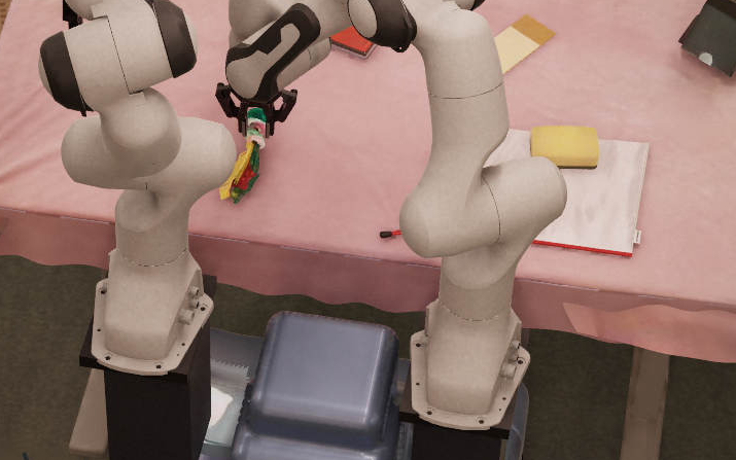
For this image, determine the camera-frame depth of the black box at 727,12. 15.2 feet
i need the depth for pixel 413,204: 12.8 feet
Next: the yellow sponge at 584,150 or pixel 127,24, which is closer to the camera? pixel 127,24
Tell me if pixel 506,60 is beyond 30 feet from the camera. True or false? false
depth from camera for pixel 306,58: 13.8 feet
